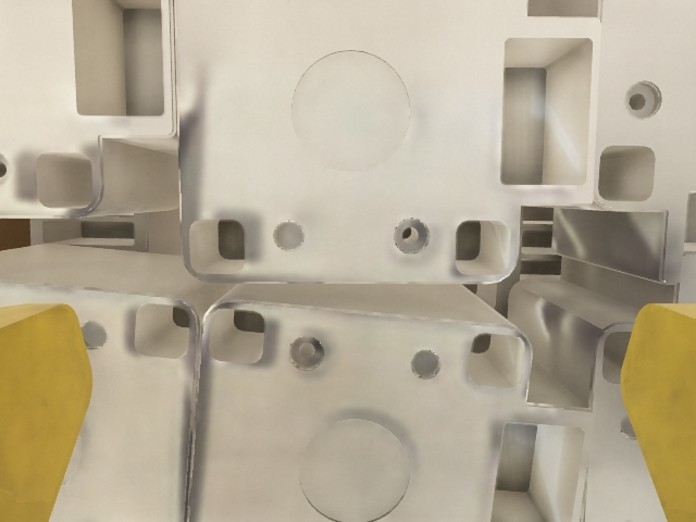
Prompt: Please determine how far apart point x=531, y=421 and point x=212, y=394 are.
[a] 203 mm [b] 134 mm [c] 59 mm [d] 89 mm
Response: c

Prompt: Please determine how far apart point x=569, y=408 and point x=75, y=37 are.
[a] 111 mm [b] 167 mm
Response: a

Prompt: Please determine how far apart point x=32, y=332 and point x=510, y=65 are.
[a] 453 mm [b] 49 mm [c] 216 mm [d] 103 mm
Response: d

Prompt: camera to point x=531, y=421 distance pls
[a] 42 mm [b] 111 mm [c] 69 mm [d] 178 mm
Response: b

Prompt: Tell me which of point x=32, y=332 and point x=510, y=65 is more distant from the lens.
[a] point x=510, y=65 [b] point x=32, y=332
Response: a

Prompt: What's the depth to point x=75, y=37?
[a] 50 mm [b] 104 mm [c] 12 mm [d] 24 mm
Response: b

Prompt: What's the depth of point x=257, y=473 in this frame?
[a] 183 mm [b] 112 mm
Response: b

